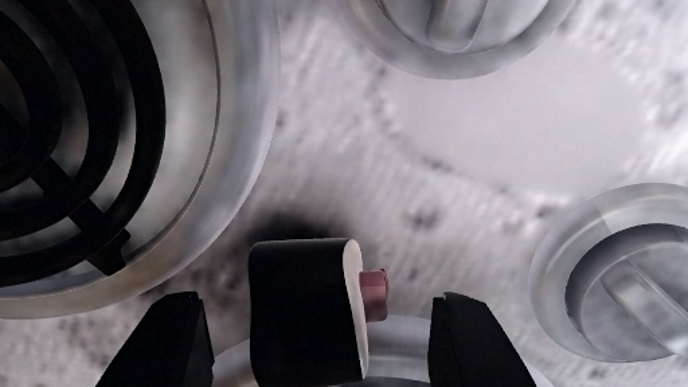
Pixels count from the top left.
Prompt: What's the distance from my viewpoint to point column 31, row 147?
A: 0.244 m
B: 0.447 m
C: 0.133 m
D: 0.072 m
Response: C: 0.133 m

Prompt: Between point column 161, row 375 and point column 464, row 320, how far is it?
A: 0.104 m
B: 0.062 m
C: 0.176 m
Response: B: 0.062 m

Prompt: What is the depth value of point column 464, row 320?
A: 0.282 m
B: 0.136 m
Response: B: 0.136 m

Prompt: Looking at this photo, what's the depth of point column 644, row 157?
A: 0.045 m
B: 0.025 m
C: 0.083 m
D: 0.154 m
Response: D: 0.154 m

Prompt: How far into the scene is point column 352, row 380, counting from the camera?
A: 0.143 m
B: 0.072 m
Response: A: 0.143 m

Prompt: What depth would a depth sensor at the camera report for point column 296, row 286?
A: 0.138 m
B: 0.282 m
C: 0.068 m
D: 0.576 m
Response: A: 0.138 m

Prompt: How far are point column 644, row 157 and point column 31, row 147 from each other?
A: 0.278 m
B: 0.068 m
C: 0.137 m
D: 0.033 m
Response: C: 0.137 m

